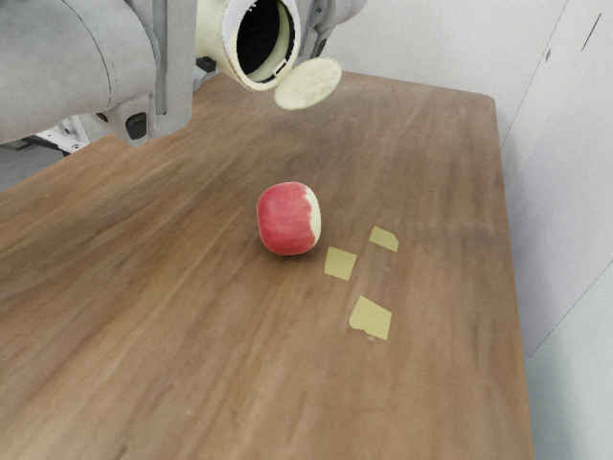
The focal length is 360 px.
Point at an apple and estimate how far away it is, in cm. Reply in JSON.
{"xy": [281, 215], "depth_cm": 32.9}
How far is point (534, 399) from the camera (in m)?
0.393
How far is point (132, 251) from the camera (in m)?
0.367
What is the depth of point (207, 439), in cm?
23.8
